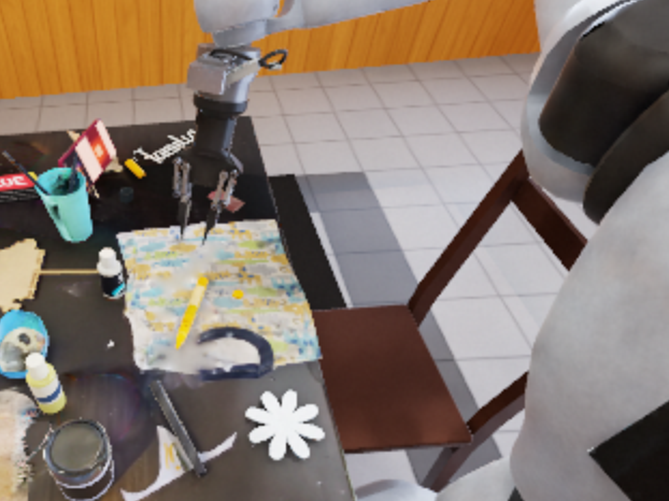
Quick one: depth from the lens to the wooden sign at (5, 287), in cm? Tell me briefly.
About 66.0 centimetres from the camera.
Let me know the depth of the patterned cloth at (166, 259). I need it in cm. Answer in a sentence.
The depth is 78.5 centimetres.
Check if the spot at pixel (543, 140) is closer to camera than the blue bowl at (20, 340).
Yep
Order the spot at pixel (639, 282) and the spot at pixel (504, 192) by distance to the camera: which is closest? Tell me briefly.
The spot at pixel (639, 282), I think.
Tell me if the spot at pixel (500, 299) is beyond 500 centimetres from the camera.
Nope
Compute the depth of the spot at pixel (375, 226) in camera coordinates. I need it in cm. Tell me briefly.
228.0 centimetres.
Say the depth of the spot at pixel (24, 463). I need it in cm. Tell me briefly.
Somewhere near 47.9 centimetres.
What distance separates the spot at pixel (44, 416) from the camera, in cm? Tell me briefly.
About 53.2 centimetres from the camera.
